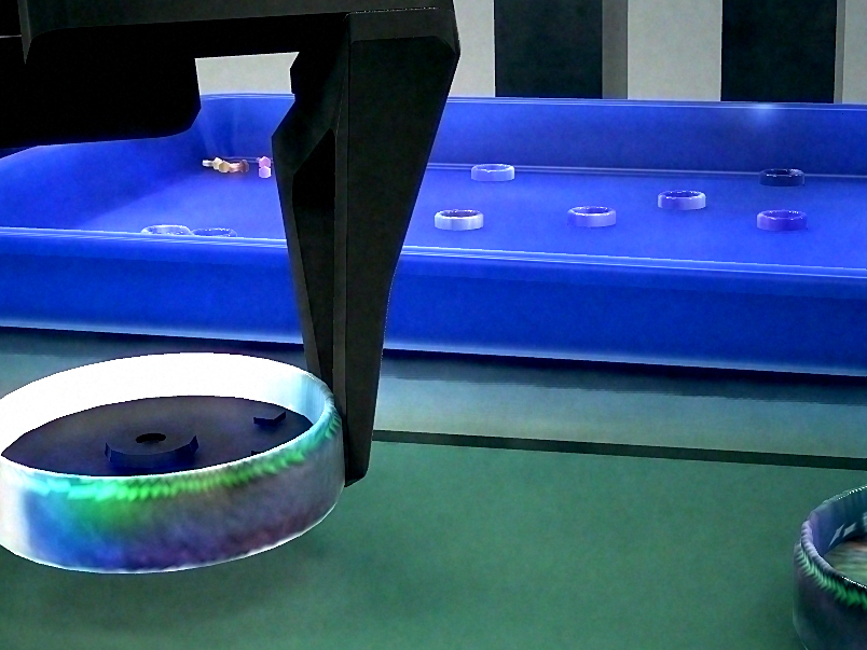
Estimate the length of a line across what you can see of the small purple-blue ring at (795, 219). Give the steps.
Real span ~ 1.4 cm
Edges: (757, 220), (807, 220)
Span in pixels = 807 - 757 = 50 px
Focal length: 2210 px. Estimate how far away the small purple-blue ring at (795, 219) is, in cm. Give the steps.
Depth = focal length * real span / span in pixels = 2210 * 1.4 / 50 = 61.9 cm
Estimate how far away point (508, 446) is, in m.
0.447
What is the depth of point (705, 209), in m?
0.651
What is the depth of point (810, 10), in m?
0.887
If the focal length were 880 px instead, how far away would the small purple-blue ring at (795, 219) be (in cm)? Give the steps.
Depth = focal length * real span / span in pixels = 880 * 1.4 / 50 = 24.6 cm
